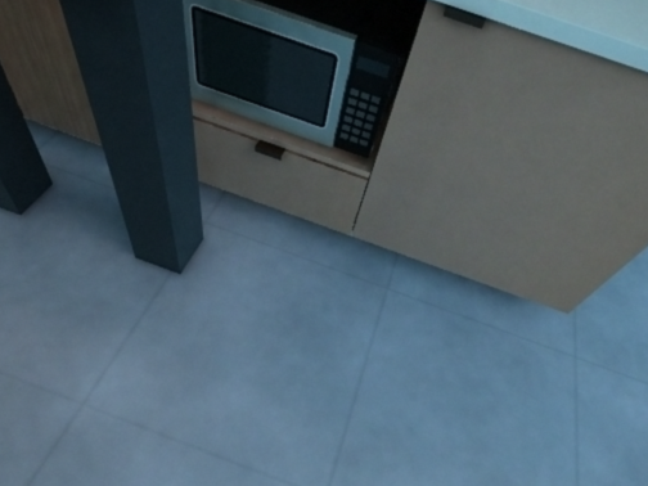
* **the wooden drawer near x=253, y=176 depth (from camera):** 1.35 m
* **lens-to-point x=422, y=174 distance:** 1.14 m
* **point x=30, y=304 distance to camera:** 1.25 m
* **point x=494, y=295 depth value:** 1.48 m
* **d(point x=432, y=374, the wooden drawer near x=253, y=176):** 0.75 m
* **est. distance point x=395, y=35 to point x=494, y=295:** 0.87 m
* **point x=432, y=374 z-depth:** 1.29 m
